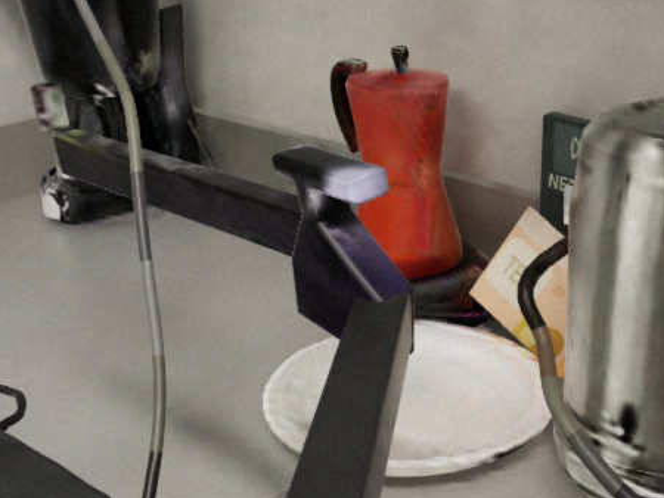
what's the real distance the point at x=635, y=209 to the point at x=509, y=354
[cm] A rough figure will do. Spell it out. Answer: twenty-seven centimetres
Range to the point at x=140, y=55? [cm] A rough figure will do. Spell it out. Answer: one hundred eighteen centimetres
From where the camera is, is the point at x=179, y=413 the more distant one compared to the point at x=213, y=324? (yes/no) Answer: no
